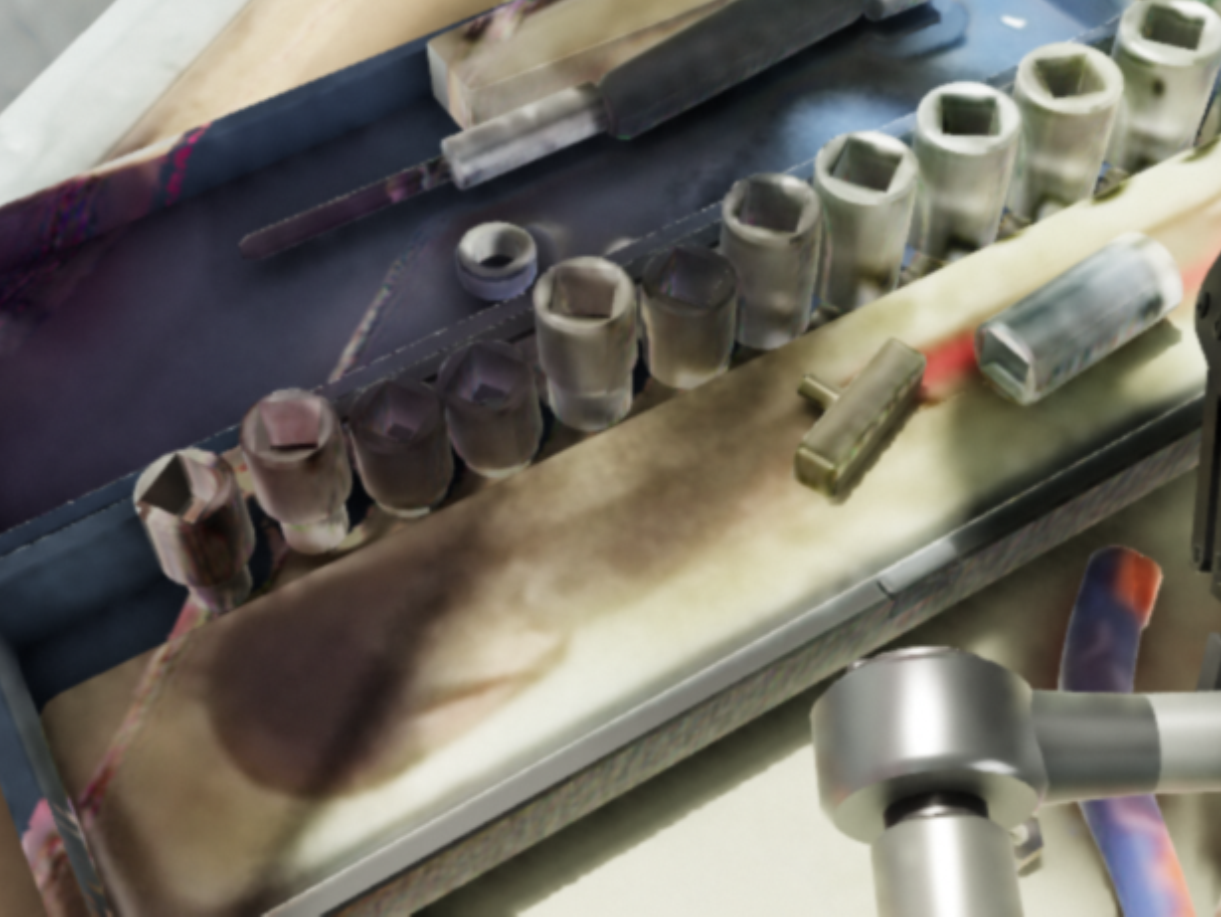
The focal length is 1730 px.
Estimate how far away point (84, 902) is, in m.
0.313
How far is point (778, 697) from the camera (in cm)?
35.3
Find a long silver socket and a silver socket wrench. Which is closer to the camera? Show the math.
Long silver socket: pixel (1088, 307), depth ≈ 37.4 cm
Silver socket wrench: pixel (1013, 734), depth ≈ 25.6 cm
Depths: 25.6 < 37.4
Closer to the camera: silver socket wrench
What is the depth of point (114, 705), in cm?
34.4
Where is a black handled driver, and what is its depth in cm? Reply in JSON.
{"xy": [768, 24], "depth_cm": 45.3}
